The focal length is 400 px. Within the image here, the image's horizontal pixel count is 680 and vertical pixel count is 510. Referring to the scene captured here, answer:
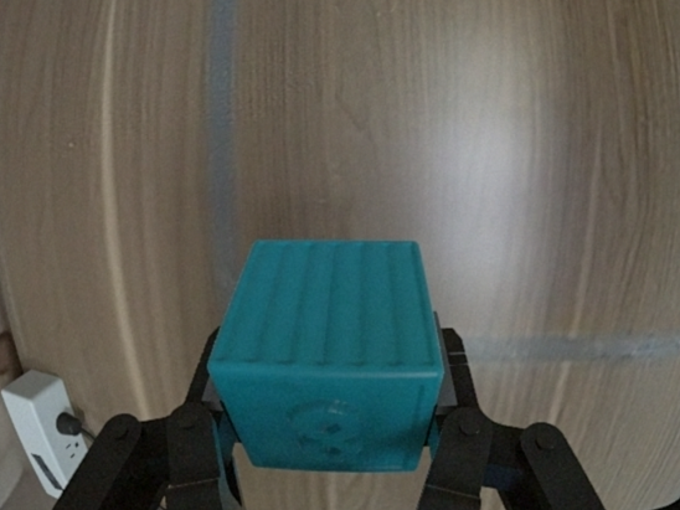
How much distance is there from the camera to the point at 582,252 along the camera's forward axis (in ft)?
0.757

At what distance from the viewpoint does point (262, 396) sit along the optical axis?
0.091 meters

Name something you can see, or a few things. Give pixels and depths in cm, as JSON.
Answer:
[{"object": "teal cube", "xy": [361, 382], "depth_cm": 8.4}, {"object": "white power outlet box", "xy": [57, 448], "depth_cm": 29.0}]

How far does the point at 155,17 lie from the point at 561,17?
27.9 centimetres

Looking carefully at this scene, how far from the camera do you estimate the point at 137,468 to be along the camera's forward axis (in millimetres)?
83

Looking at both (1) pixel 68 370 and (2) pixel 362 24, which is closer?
(2) pixel 362 24

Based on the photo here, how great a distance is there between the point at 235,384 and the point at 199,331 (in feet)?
0.682

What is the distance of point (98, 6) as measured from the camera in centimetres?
23.1

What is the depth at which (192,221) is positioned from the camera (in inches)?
10.23

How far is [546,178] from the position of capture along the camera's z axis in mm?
224

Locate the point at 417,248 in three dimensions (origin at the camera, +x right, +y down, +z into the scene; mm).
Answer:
(24, -2, 121)

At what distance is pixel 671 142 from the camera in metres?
0.203

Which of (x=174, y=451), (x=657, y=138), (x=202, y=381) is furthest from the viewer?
(x=657, y=138)

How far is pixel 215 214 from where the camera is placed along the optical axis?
0.257 meters

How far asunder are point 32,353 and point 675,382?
0.610m

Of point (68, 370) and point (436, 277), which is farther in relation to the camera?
point (68, 370)

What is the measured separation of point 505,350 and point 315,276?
19.7 centimetres

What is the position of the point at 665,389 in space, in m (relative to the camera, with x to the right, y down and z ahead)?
(0.276, 0.115, 0.243)
